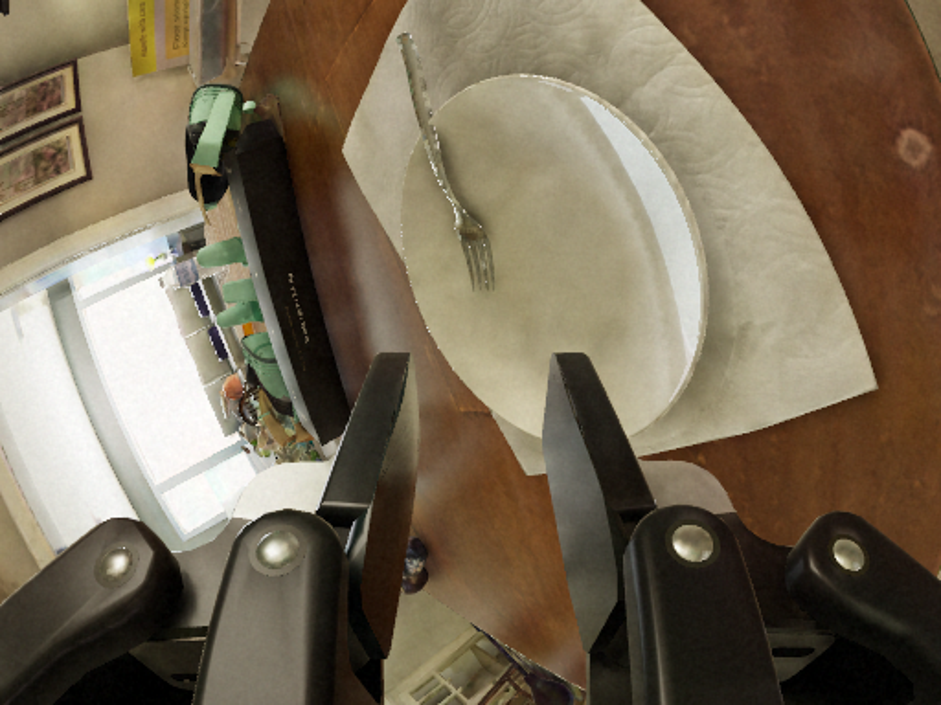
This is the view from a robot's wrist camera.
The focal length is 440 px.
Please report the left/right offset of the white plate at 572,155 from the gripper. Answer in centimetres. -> It's 4.9 cm to the right.
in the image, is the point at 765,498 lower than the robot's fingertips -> Yes.
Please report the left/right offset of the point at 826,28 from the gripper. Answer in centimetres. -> It's 13.6 cm to the right.
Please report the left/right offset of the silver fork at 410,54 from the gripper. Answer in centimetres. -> It's 3.8 cm to the left.
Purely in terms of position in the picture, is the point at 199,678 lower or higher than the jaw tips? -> The point at 199,678 is lower in the picture.
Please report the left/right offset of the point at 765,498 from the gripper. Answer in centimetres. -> It's 16.6 cm to the right.
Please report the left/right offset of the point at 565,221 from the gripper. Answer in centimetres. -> It's 5.0 cm to the right.
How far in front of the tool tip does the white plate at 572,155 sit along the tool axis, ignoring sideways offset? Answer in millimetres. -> Looks like 157 mm.
